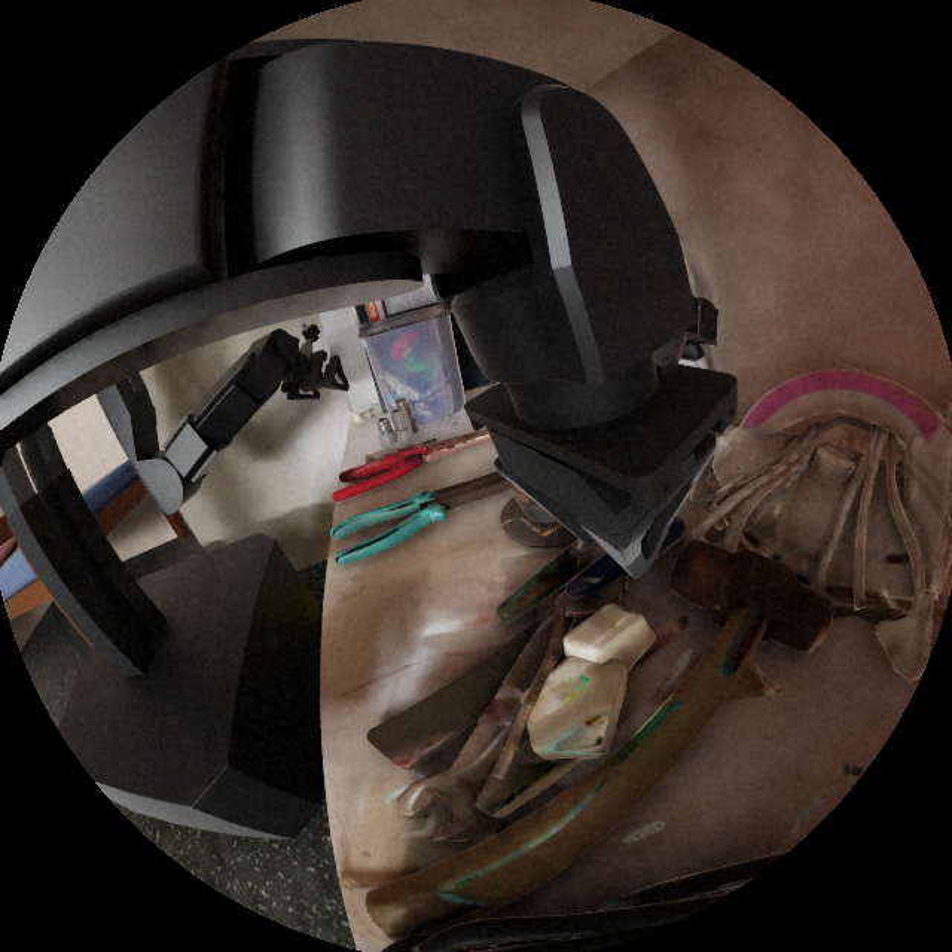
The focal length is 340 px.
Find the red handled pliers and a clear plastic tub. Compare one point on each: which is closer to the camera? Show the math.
Red handled pliers: pixel (403, 458), depth: about 41.5 cm
Clear plastic tub: pixel (426, 351), depth: about 50.0 cm
Compare the depths: 41.5 < 50.0
Closer: red handled pliers
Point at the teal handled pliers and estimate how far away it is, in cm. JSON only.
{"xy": [478, 487], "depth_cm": 31.5}
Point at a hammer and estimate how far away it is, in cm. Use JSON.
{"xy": [790, 610], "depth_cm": 10.5}
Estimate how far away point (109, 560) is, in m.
0.33
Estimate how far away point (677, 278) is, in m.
0.07
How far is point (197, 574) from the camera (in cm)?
55.2
